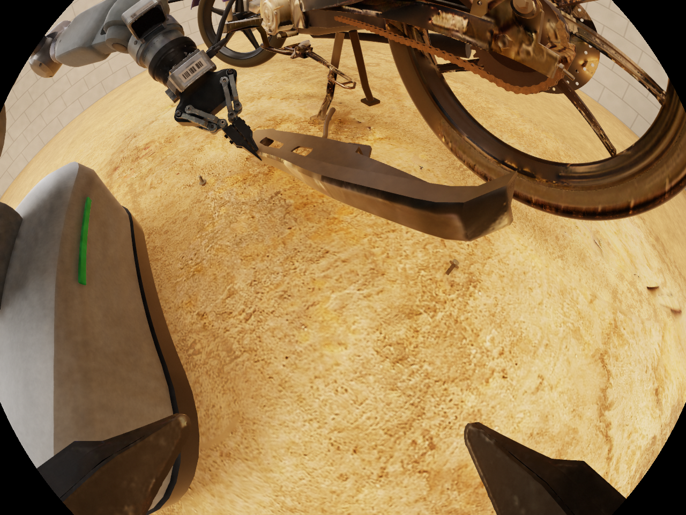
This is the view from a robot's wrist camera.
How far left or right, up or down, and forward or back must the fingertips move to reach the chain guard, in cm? right: 2.8 cm, up: 7.4 cm, forward: 4.1 cm
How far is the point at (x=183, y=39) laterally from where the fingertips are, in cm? left: 18.2 cm
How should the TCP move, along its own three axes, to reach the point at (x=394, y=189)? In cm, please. right: 2.7 cm, up: 7.7 cm, forward: 4.4 cm
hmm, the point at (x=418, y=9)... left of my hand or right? right
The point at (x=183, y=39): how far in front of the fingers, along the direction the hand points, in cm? 12.6 cm
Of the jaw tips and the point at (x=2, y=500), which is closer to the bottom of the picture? the point at (x=2, y=500)
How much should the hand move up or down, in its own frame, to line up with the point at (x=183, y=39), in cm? up: 30.2 cm
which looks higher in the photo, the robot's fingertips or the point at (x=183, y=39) the point at (x=183, y=39)
